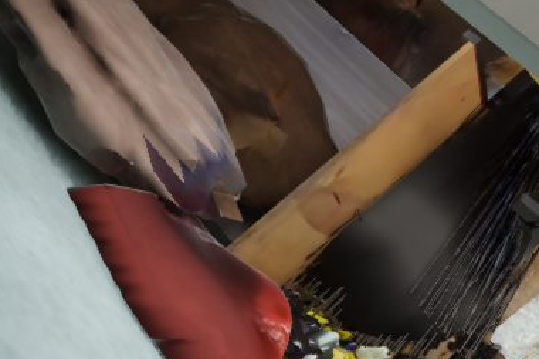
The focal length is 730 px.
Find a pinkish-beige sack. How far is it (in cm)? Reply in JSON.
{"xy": [101, 53], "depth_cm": 95.7}
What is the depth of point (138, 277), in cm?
85.7
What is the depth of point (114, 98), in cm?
95.9
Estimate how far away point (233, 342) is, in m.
0.84
